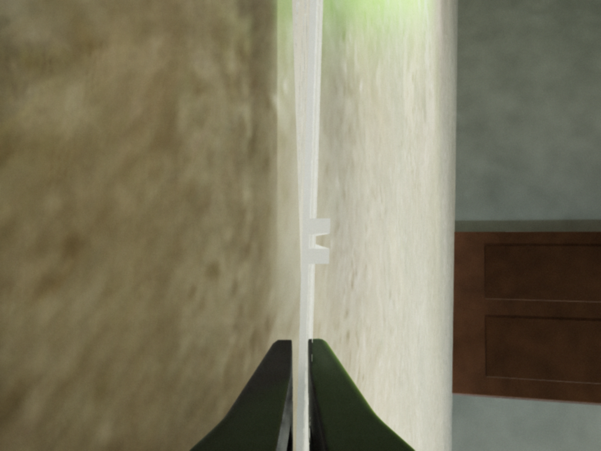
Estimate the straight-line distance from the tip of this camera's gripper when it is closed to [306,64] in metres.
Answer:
0.059

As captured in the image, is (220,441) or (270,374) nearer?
(220,441)

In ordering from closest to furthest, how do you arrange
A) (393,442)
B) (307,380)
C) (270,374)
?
(393,442) → (270,374) → (307,380)

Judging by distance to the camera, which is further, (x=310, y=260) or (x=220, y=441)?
(x=310, y=260)

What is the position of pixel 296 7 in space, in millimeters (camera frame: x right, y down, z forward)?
(-2, -107, 300)

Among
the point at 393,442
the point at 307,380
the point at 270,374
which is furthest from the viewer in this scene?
the point at 307,380

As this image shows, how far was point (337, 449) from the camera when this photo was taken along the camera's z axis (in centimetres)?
6.9

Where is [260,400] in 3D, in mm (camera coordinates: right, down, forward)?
(-6, 24, 83)

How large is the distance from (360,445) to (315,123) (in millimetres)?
62

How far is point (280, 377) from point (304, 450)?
0.109ft

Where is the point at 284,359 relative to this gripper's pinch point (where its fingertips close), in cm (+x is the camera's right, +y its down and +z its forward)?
(-0.3, -0.5, -1.5)

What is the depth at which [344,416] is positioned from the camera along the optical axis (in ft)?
0.256

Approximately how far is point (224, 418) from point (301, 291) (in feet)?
0.083

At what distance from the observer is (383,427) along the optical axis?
0.075 m

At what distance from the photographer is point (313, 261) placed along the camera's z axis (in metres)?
0.096

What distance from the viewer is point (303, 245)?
96 millimetres

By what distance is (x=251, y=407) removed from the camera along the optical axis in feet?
0.266

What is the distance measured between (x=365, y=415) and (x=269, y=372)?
20mm

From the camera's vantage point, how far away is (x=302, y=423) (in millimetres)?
96

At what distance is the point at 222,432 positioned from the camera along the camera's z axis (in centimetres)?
7.4

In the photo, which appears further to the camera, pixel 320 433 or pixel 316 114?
pixel 316 114

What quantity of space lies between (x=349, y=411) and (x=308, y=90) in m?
0.049

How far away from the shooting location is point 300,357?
9.6 cm

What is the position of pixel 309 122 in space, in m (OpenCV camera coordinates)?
(0.001, -0.016, 0.097)
